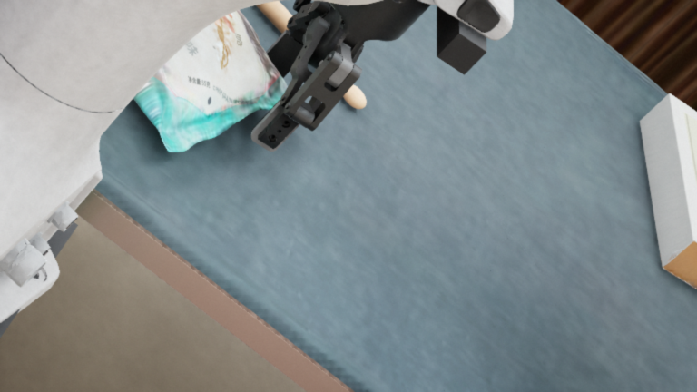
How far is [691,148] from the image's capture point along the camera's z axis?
2.16 metres

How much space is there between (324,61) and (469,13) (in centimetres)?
10.7

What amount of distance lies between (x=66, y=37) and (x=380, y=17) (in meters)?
0.39

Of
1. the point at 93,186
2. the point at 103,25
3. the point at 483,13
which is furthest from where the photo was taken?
the point at 483,13

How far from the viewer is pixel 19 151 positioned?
137.5 centimetres

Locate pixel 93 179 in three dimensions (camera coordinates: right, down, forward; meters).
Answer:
(-0.153, -0.010, 1.451)

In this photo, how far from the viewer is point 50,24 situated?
52.85 inches

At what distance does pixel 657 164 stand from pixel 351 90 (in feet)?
1.26

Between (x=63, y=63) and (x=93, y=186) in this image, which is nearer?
(x=63, y=63)

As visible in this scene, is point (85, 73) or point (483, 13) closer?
point (85, 73)

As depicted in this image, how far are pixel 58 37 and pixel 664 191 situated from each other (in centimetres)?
89.6

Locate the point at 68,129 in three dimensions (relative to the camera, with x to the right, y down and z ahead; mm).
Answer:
(-160, -38, 1384)

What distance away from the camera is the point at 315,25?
172.2 cm

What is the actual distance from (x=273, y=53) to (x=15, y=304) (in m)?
0.43

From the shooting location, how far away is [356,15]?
1693 millimetres

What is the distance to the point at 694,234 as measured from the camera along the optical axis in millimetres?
2049

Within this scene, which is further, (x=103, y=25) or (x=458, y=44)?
(x=458, y=44)

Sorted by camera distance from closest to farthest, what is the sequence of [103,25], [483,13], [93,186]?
1. [103,25]
2. [93,186]
3. [483,13]

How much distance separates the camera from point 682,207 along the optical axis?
208.4cm

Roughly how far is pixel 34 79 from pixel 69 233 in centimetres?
19.0

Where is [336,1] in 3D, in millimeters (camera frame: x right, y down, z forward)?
(-7, -106, 1316)

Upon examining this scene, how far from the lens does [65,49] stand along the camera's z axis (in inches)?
53.04

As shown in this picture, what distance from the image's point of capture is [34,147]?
1379 millimetres
